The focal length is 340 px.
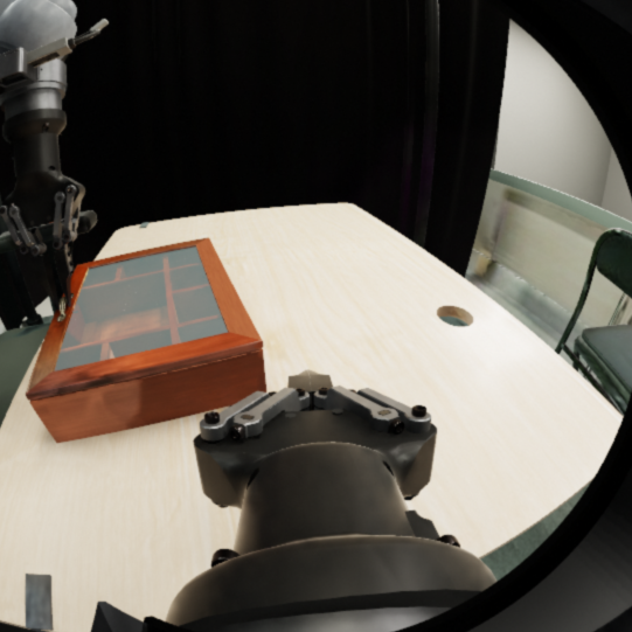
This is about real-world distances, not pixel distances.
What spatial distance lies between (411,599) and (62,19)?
16.77 inches

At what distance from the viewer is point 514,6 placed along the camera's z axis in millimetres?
9

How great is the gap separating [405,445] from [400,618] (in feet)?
0.269

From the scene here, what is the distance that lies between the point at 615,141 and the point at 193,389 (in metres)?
0.270

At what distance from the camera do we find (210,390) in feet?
0.840

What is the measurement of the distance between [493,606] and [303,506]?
63 mm

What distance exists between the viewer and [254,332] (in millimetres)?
262

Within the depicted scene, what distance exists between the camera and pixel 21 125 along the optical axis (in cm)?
18.7

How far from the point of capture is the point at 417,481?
11.3 cm

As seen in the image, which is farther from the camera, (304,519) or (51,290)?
(51,290)

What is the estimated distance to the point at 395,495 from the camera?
76 millimetres

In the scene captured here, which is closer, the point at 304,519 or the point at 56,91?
the point at 304,519

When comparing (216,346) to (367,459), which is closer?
(367,459)

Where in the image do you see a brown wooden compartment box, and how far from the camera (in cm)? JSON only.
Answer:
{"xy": [138, 324], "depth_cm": 27.4}

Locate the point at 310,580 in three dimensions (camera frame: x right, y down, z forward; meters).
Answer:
(0.000, 0.035, 0.036)

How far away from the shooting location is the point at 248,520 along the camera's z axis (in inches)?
2.78

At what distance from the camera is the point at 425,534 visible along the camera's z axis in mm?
62

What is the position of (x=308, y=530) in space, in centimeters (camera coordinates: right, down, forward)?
(-0.1, 4.2, 5.7)
